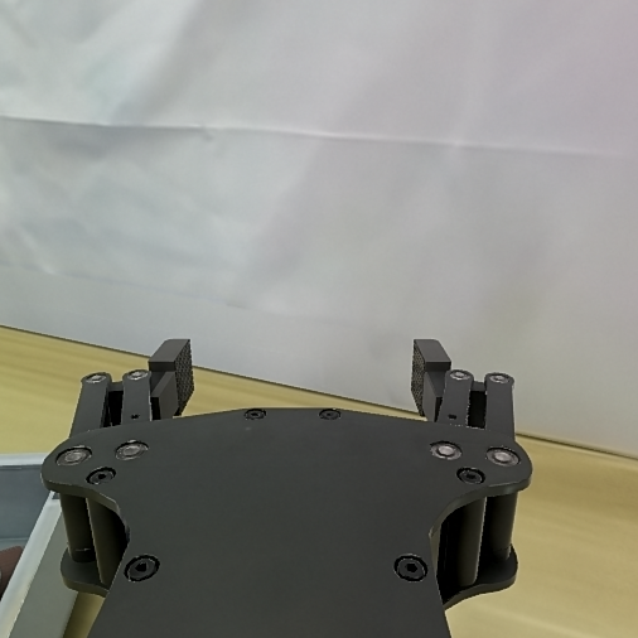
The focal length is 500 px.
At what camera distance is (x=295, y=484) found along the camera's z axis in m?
0.086

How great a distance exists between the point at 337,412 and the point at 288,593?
4.9cm

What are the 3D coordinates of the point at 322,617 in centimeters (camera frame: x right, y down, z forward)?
(0.0, 3.7, 6.2)

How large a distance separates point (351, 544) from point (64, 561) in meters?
0.062

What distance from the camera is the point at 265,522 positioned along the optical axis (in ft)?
0.255

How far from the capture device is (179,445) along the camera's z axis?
0.321 ft

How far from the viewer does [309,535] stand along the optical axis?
0.246 ft

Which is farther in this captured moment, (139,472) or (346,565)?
(139,472)

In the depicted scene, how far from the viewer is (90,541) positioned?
9.7 centimetres

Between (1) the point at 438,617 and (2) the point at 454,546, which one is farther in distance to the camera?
(2) the point at 454,546

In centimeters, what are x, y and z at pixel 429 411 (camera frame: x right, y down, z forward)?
(3.0, 2.6, 13.8)

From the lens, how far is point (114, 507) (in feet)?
0.272

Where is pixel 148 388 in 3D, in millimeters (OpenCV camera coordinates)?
(-43, 18, 128)

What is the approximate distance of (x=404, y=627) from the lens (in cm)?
6.1

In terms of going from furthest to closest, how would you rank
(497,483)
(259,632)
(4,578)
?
(4,578) → (497,483) → (259,632)

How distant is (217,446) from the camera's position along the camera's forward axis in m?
0.097

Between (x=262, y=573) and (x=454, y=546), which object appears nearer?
(x=262, y=573)

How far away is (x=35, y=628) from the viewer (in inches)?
10.02

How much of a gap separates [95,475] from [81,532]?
0.016 metres

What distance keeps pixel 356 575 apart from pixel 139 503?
0.122ft

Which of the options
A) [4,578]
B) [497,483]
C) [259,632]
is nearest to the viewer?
[259,632]

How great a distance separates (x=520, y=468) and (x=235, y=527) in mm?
51
